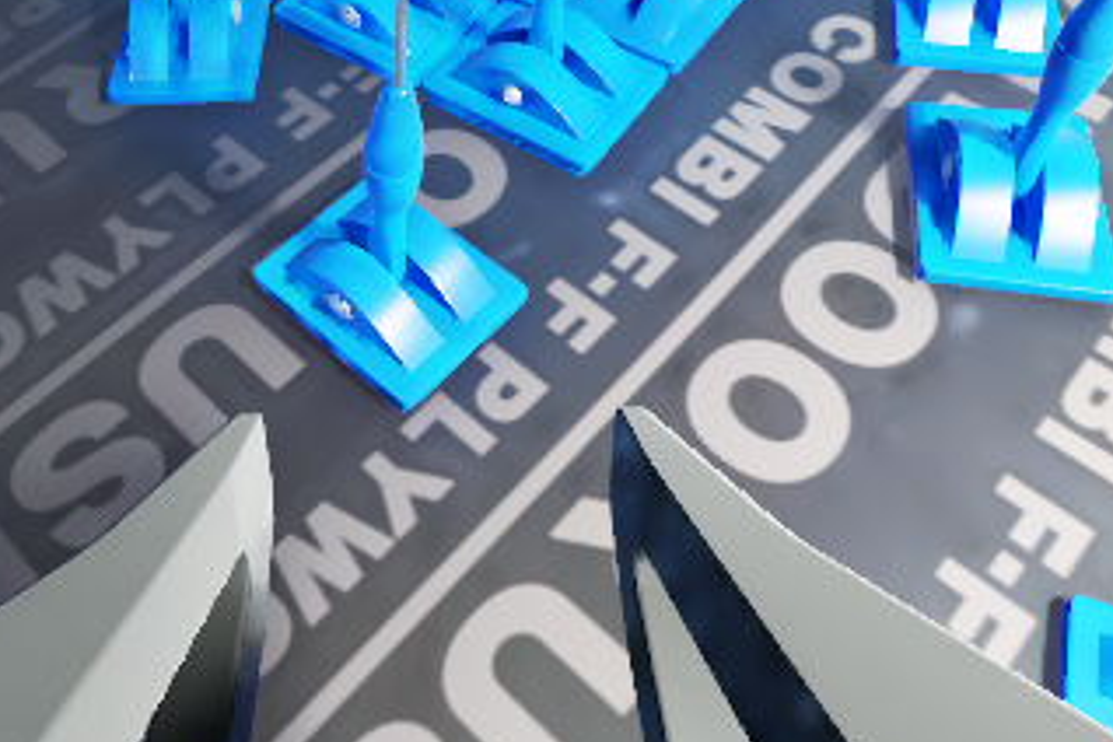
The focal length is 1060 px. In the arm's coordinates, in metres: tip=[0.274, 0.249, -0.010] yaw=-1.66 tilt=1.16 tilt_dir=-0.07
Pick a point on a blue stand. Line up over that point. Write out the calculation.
Blue stand: pixel (358, 288)
Spot straight below the gripper: (464, 636)
Gap right in the image ~ -0.017 m
Gap up in the image ~ 0.058 m
Image right, in the arm's axes = (cos(yaw), sin(yaw)) = (cos(-1.66), sin(-1.66)) = (-0.089, -0.996)
Image up, in the arm's axes = (-sin(yaw), cos(yaw)) = (0.996, -0.089)
Move = gap right * image right + gap up * image up = -0.017 * (-0.089, -0.996) + 0.058 * (0.996, -0.089) = (0.059, 0.012) m
Target = tip + move = (0.274, 0.249) + (0.059, 0.012) = (0.333, 0.261) m
Distance to move = sqrt(0.059**2 + 0.012**2) = 0.060 m
Lined up before moving (within 0.02 m)? 0.060 >= 0.02, so no
